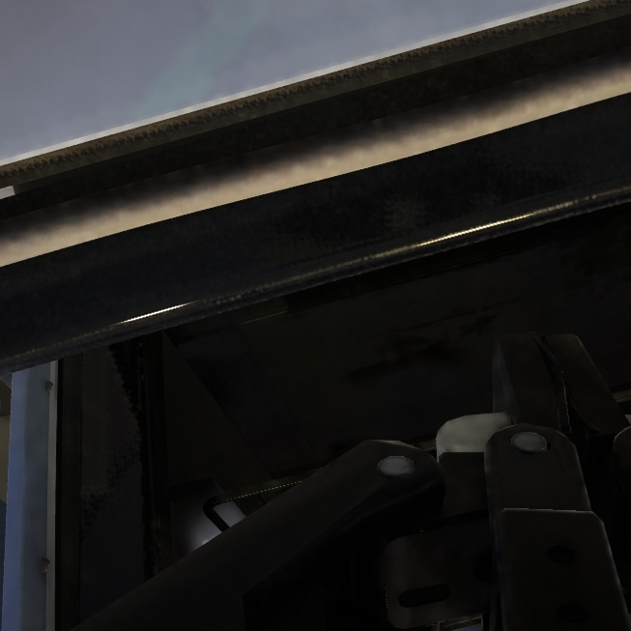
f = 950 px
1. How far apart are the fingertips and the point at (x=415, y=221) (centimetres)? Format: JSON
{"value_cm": 7.9}
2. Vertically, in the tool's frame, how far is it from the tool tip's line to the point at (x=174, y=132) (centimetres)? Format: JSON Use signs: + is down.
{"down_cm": -3.7}
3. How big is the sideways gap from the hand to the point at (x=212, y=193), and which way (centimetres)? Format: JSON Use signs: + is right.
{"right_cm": -6.8}
